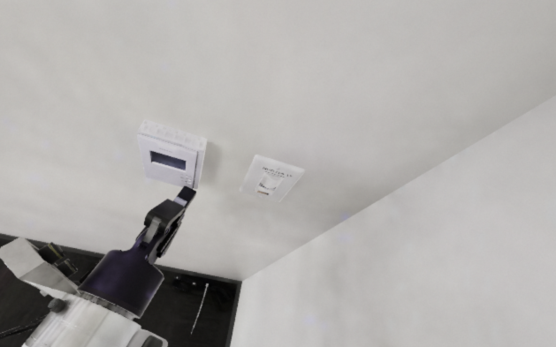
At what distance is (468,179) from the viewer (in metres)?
0.277

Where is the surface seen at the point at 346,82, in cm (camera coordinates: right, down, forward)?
(6.6, -8.8, 23.7)

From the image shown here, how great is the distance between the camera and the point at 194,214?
563 millimetres

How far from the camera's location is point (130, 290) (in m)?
0.263

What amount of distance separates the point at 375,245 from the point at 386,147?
6.63 inches

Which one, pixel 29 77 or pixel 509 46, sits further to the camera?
pixel 29 77

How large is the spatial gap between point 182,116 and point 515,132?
360mm

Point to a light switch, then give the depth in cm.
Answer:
(282, 177), 37.7 cm

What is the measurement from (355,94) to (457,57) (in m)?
0.084

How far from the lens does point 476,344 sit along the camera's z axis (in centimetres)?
22.4

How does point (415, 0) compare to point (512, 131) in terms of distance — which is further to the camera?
point (512, 131)

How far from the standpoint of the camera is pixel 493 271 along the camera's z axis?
0.749ft

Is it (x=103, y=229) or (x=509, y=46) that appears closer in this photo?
(x=509, y=46)

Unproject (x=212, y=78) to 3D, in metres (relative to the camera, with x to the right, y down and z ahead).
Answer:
(-0.067, -0.098, 0.251)

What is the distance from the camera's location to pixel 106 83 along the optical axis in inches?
10.74

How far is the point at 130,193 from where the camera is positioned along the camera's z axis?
0.513 m

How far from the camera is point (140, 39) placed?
0.737ft

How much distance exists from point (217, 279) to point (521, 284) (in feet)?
4.081

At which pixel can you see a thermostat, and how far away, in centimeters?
(159,145), 31.5 centimeters
